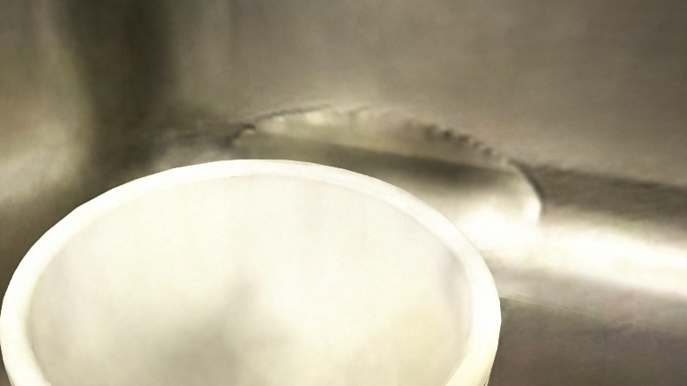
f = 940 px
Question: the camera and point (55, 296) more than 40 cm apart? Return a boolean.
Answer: false

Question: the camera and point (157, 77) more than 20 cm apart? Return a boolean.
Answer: true

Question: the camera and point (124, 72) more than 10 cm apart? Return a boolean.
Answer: true

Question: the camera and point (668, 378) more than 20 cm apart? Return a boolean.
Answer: true

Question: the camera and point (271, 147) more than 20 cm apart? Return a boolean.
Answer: true

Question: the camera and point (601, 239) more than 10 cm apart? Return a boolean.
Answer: true

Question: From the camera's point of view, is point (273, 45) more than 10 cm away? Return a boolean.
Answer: true

